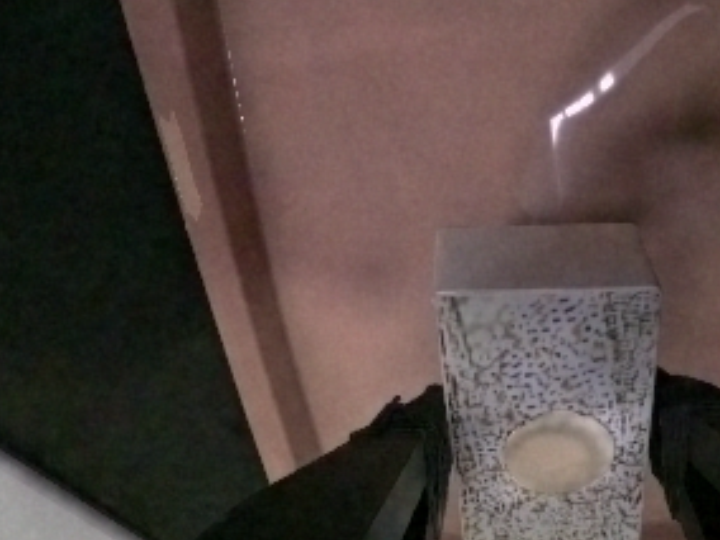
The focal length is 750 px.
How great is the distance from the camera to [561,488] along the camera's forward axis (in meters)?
0.132

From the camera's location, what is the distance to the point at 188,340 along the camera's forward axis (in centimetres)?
20.3

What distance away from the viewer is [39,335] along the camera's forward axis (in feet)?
0.678

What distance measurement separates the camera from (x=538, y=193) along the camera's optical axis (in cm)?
16.6

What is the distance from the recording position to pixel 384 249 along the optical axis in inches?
7.00

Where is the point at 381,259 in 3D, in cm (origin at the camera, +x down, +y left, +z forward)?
(-0.2, -0.7, 17.9)

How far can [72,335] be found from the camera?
0.206m

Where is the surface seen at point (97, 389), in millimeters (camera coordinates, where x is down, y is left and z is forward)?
(33, 67, 215)

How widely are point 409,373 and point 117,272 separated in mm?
74

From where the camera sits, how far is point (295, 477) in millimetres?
106

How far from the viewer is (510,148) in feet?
0.529
